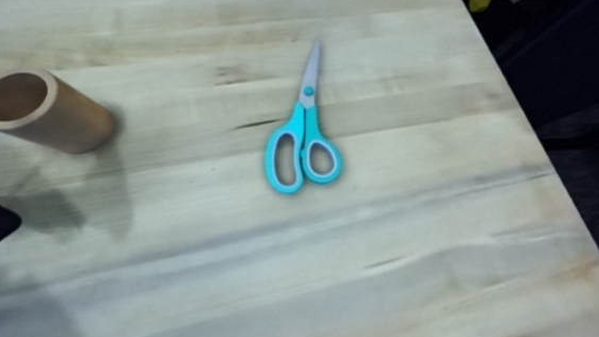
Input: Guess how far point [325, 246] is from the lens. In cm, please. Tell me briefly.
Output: Point [325, 246] sits 20.8 cm from the camera.
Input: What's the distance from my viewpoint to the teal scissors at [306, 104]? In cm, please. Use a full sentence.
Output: The camera is separated from the teal scissors at [306, 104] by 24.1 cm.
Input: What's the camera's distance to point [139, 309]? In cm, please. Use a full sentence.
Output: The distance from the camera to point [139, 309] comes out to 19.5 cm.
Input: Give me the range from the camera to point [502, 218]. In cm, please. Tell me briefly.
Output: The distance from the camera to point [502, 218] is 21.5 cm.
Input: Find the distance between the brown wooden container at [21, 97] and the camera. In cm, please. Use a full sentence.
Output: The photo places the brown wooden container at [21, 97] at a depth of 20.3 cm.
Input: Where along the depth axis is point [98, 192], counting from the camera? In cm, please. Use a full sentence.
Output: Relative to the camera, point [98, 192] sits at a depth of 22.0 cm.
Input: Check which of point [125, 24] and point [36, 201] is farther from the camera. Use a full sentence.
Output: In this photo, of point [125, 24] and point [36, 201], the more distant one is point [125, 24].
